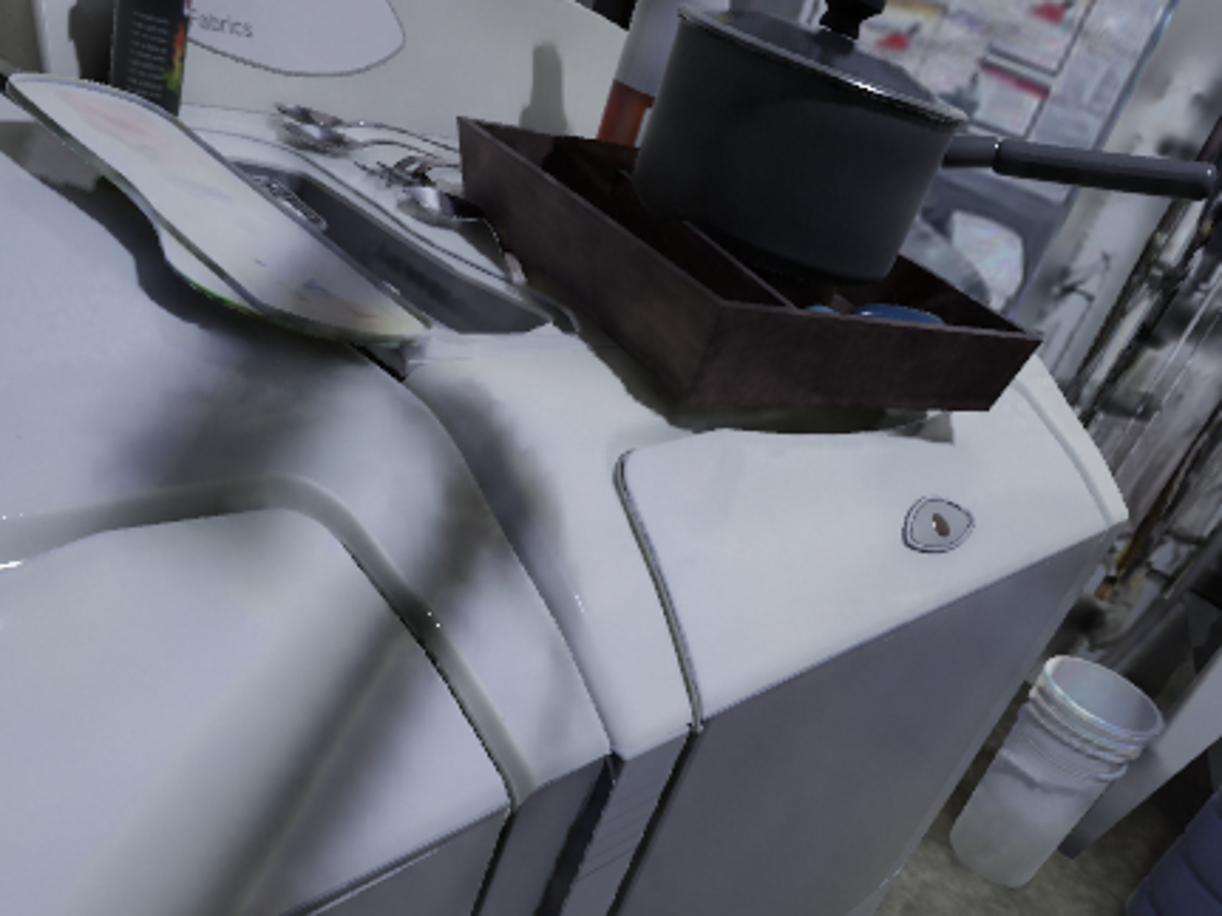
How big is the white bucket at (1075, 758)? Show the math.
Real size ≈ 40.7 cm
Edge pixels: (961, 861), (1120, 678)
Apparent size = sqrt((1120 - 961)^2 + (861 - 678)^2) = 242 px
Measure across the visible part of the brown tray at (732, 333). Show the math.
Real size ≈ 37.1 cm
Edge pixels: (465, 197), (992, 405)
Apparent size = sqrt((992 - 465)^2 + (405 - 197)^2) = 567 px
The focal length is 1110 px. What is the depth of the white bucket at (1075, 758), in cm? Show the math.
Depth = focal length * real size / apparent size = 1110 * 40.7 / 242 = 186.7 cm
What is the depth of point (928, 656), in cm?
74.0
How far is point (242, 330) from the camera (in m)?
0.490
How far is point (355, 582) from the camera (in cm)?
42.0
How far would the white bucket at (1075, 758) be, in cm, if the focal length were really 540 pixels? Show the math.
Depth = focal length * real size / apparent size = 540 * 40.7 / 242 = 90.8 cm
